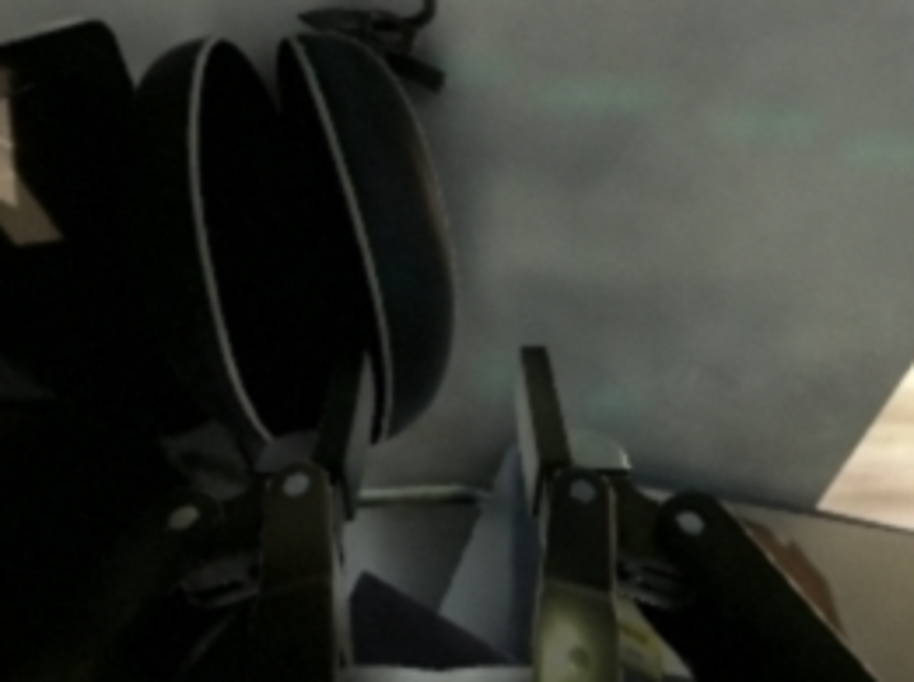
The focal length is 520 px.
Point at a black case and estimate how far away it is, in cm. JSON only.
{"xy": [246, 253], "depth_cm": 19.1}
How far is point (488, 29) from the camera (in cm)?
15.4
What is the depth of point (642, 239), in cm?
18.8
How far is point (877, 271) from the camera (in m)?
0.18
